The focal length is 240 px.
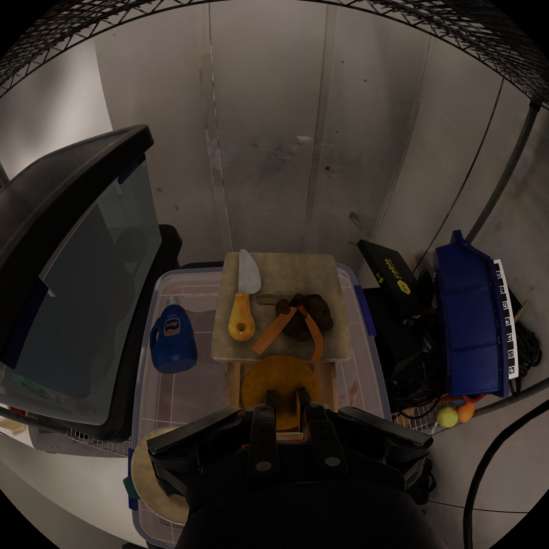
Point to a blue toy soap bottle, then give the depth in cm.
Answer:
[179, 353], 28.4 cm

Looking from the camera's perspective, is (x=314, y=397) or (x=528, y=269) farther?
(x=528, y=269)

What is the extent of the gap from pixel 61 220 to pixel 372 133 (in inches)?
44.49

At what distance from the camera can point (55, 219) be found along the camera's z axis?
0.594 ft

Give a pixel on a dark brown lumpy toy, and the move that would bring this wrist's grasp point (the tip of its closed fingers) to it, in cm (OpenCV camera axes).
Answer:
(308, 319), offset (2.5, -4.9, 6.5)

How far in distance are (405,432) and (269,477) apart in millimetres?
68

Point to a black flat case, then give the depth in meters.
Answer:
(427,283), 0.532 meters

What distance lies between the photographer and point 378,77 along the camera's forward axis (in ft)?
2.213

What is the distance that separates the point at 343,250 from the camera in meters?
1.490

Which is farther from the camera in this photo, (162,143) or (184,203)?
(184,203)

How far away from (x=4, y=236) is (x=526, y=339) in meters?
1.032

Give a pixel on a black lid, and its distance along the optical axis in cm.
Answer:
(63, 179), 22.7 cm

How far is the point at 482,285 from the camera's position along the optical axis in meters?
0.363

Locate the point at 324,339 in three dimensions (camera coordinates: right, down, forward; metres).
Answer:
(0.053, 0.068, 0.241)

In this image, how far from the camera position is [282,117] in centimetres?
83.0

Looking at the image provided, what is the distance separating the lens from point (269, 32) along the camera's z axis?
0.542 metres

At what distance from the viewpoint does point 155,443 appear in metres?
0.078

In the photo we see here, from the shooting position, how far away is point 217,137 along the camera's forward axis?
875 millimetres

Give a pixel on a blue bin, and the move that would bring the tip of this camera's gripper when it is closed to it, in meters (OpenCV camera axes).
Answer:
(457, 300), offset (0.363, -0.041, 0.218)

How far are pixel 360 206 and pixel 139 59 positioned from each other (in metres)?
1.274

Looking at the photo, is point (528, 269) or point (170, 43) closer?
point (528, 269)

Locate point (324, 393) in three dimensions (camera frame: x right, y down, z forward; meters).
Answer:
(0.057, 0.137, 0.250)

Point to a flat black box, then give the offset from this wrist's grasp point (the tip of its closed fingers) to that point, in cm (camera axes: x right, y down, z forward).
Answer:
(396,289), offset (26.4, -6.1, 32.4)
